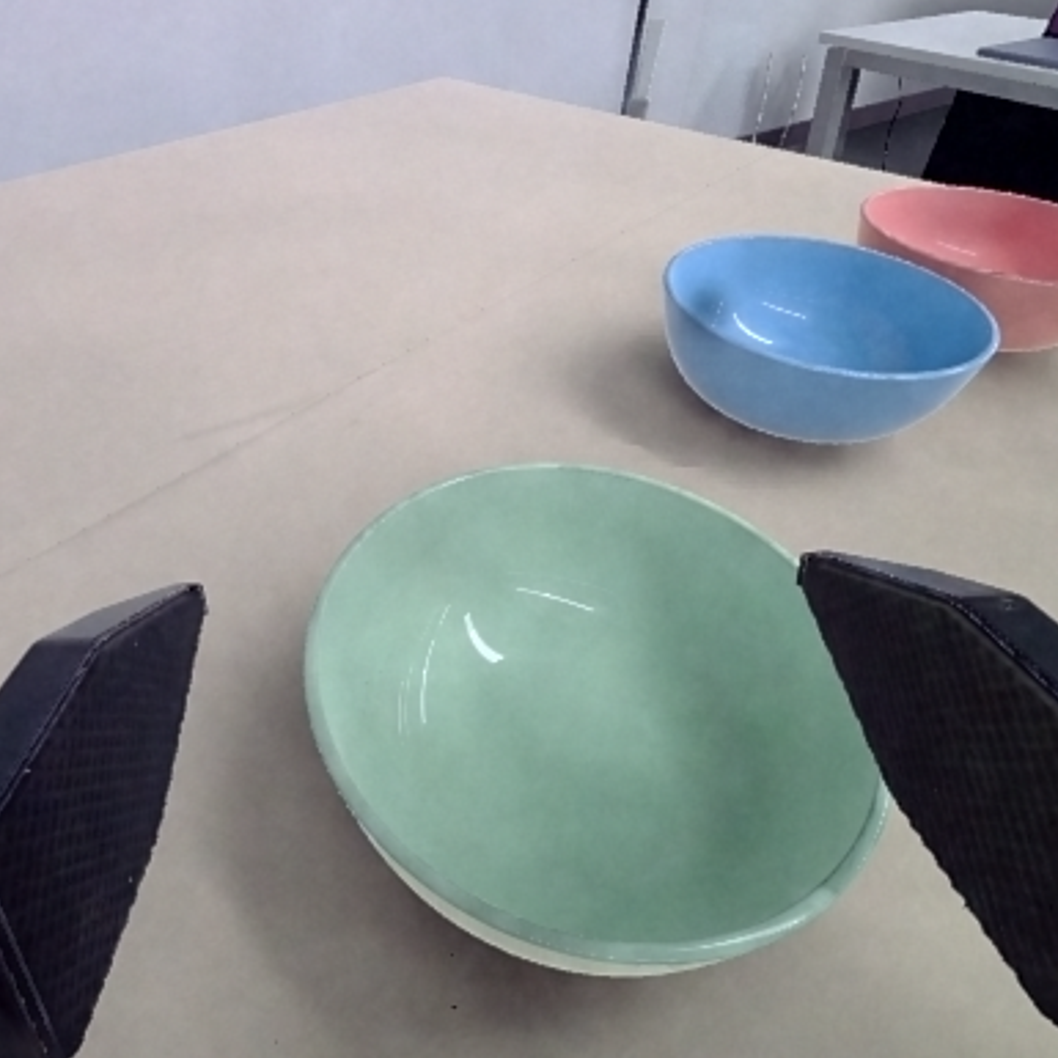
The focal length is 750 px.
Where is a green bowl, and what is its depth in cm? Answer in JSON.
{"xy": [680, 666], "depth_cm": 22.5}
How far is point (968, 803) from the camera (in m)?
0.07
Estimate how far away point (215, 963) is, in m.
0.17
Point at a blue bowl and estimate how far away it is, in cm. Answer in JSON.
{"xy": [828, 377], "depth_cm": 27.7}
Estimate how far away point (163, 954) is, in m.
0.17
